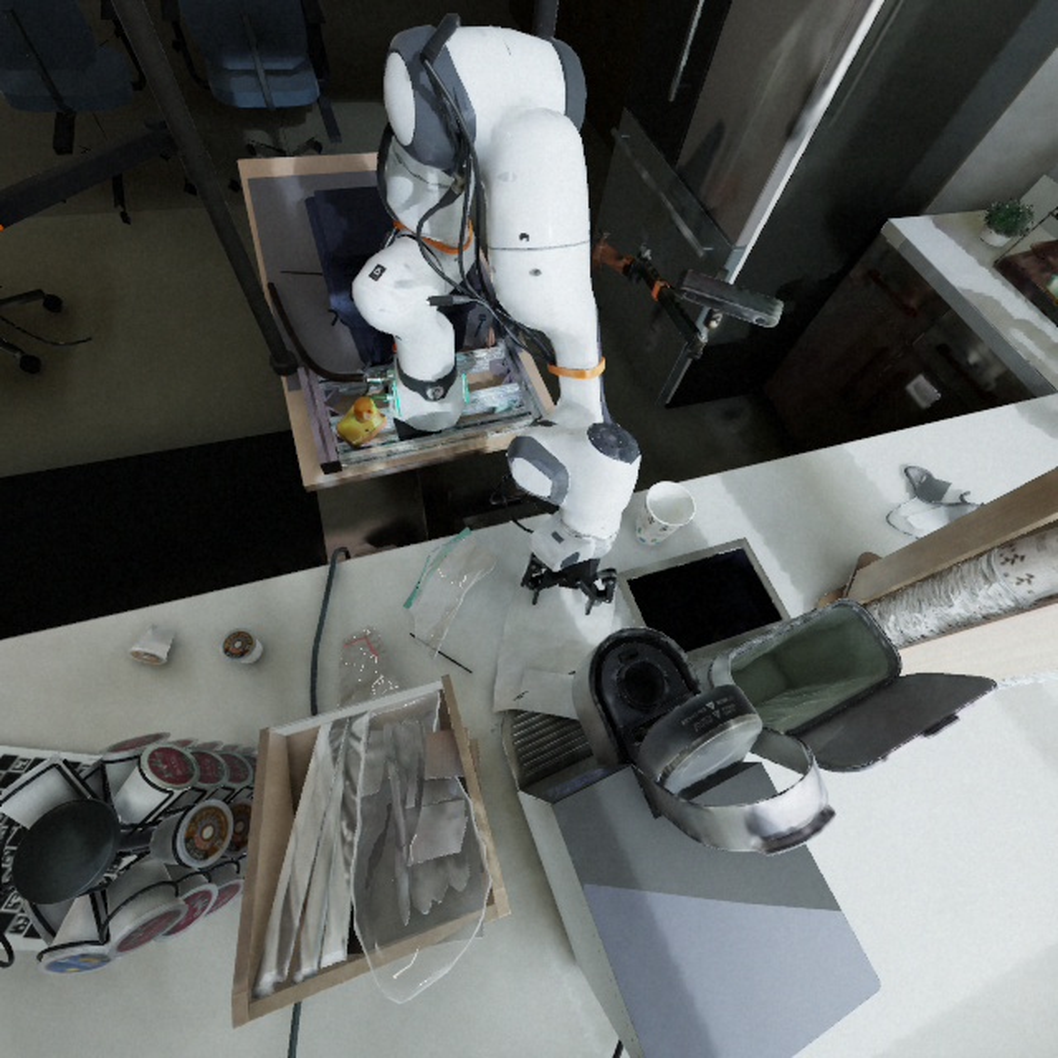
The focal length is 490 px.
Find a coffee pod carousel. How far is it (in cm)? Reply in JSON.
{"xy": [86, 842], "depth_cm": 36.3}
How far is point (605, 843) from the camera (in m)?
0.42
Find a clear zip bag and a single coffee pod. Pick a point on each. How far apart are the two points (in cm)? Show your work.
Clear zip bag: at (445, 581), depth ≈ 77.9 cm
Single coffee pod: at (159, 642), depth ≈ 71.4 cm
Gap in the image plane ≈ 41.7 cm
Depth gap = 77.9 − 71.4 = 6.5 cm
Total distance = √(gap in the image plane² + depth gap²) = √(41.7² + 6.5²) = 42.2 cm
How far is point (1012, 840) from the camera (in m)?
0.77
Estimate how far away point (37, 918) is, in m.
0.38
